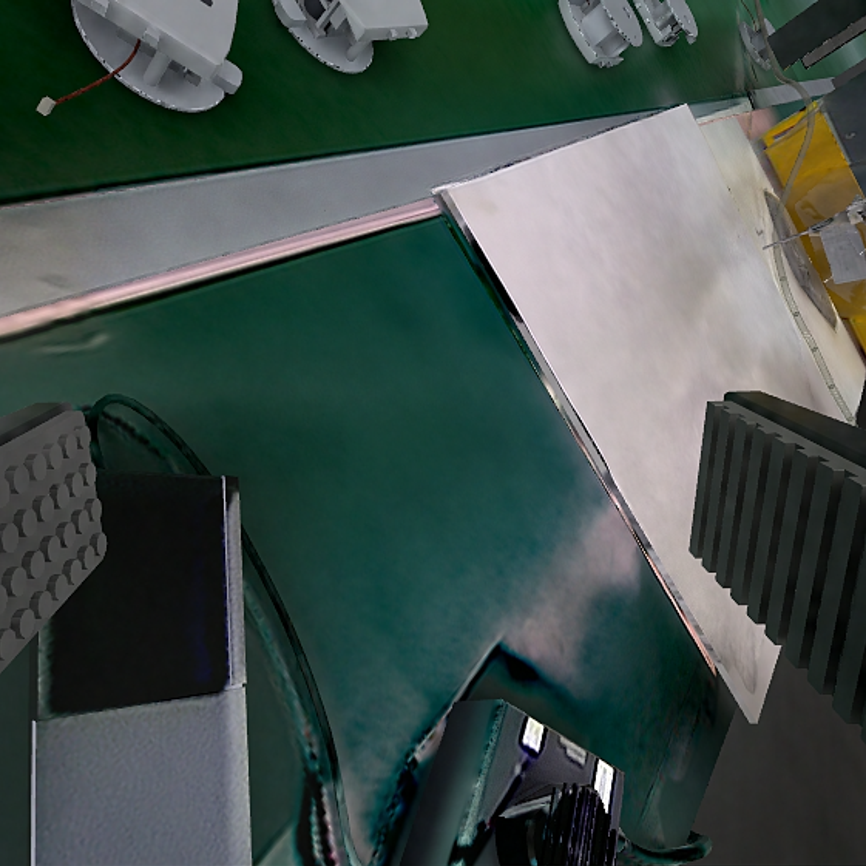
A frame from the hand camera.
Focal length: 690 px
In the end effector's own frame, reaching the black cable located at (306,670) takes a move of 3.1 cm to the left, 11.2 cm down and 10.1 cm forward.
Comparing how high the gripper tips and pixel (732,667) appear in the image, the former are higher.
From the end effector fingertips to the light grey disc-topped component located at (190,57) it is 22.5 cm.
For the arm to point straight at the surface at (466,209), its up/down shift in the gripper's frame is 4.5 cm up.
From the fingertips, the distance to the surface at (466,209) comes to 31.3 cm.
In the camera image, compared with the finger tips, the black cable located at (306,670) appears lower.
